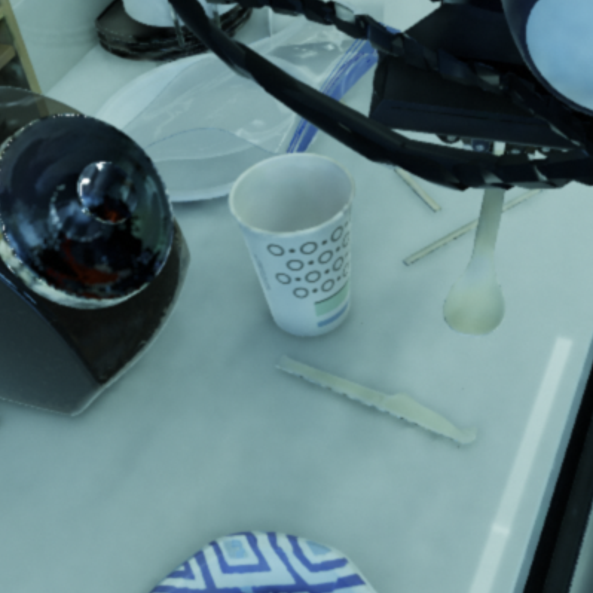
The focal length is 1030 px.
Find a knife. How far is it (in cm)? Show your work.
Pixel: (419, 412)
Edge pixels: (282, 356), (475, 435)
Span in the image = √((475 - 282)² + (435 - 356)²) = 209 px
Real span ≈ 15.2 cm
Distance = focal length · real span / span in the image = 1030 · 15.2 / 209 = 74.9 cm
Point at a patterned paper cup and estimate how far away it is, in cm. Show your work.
Pixel: (314, 284)
Edge pixels: (291, 153), (291, 334)
Span in the image = 334 - 153 = 181 px
Real span ≈ 13.4 cm
Distance = focal length · real span / span in the image = 1030 · 13.4 / 181 = 76.3 cm
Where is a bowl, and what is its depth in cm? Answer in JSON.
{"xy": [238, 559], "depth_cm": 59.9}
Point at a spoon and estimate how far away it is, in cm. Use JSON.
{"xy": [470, 315], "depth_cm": 62.8}
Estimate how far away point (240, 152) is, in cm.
94.5
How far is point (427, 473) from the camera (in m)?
0.664
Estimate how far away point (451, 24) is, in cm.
50.6
